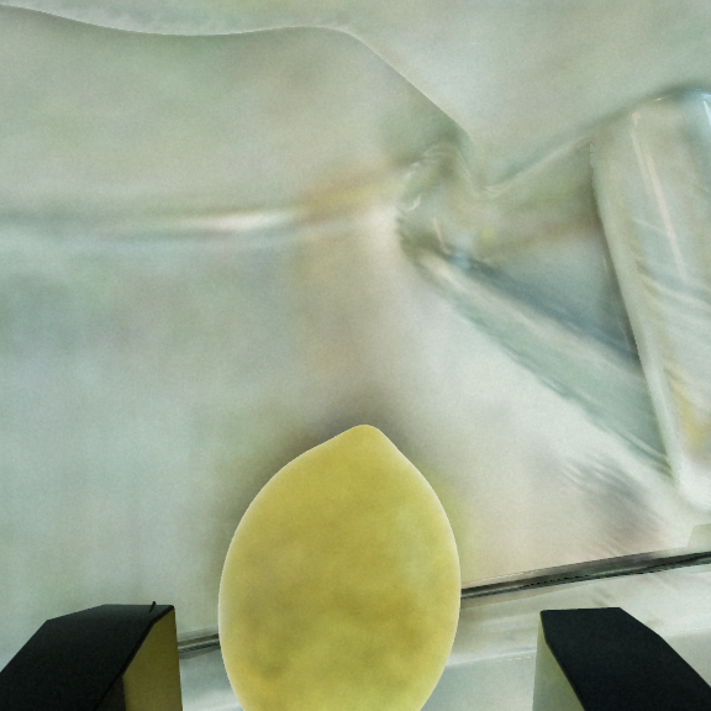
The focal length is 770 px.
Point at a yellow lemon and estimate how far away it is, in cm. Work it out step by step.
Location: (380, 572)
Endpoints: (223, 567), (458, 567)
Size in the image = 458 - 223 = 235 px
True size: about 3.8 cm
Depth = focal length * true size / size in the image = 770 * 3.8 / 235 = 12.5 cm
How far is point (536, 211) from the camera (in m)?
0.152
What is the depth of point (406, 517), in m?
0.121
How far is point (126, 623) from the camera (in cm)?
9.7
